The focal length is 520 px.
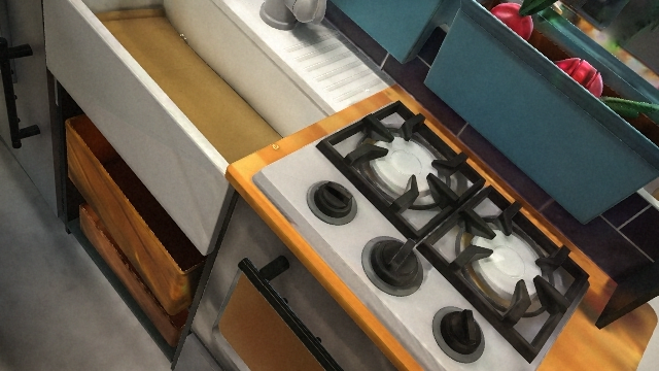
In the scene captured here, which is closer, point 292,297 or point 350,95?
point 292,297

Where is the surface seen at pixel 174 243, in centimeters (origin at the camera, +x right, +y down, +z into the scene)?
(-24.8, 9.3, 83.0)

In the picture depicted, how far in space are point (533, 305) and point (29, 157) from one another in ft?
2.851

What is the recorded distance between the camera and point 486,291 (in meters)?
0.484

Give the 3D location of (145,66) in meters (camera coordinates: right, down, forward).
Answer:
(-0.231, -0.150, 0.654)

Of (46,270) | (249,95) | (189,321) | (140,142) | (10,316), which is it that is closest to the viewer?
(140,142)

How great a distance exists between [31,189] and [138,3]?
0.526 meters

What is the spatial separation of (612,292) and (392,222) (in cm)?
27.0

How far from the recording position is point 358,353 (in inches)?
19.51

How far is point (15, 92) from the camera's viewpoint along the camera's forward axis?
83.5 cm

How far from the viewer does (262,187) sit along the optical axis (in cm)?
48.1

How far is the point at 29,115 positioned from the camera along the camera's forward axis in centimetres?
83.3

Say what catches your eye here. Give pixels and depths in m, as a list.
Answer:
- stove knob (390,261): 0.445 m

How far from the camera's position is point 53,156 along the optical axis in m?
0.827

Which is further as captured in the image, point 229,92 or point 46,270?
point 46,270

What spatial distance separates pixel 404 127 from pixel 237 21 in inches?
9.92

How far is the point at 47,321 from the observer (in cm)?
88.8

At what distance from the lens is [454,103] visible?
22.96 inches
